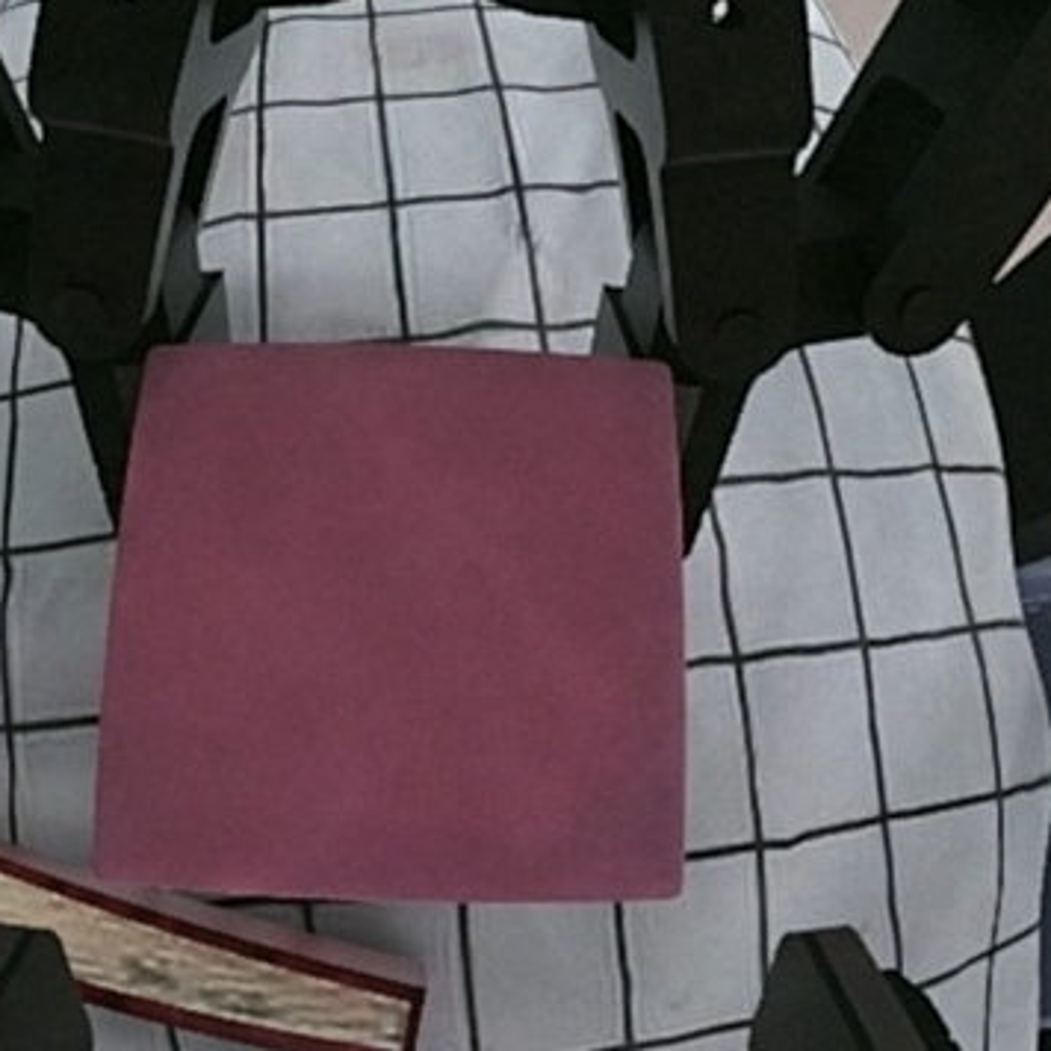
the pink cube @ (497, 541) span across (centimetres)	5
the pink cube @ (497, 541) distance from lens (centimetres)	7
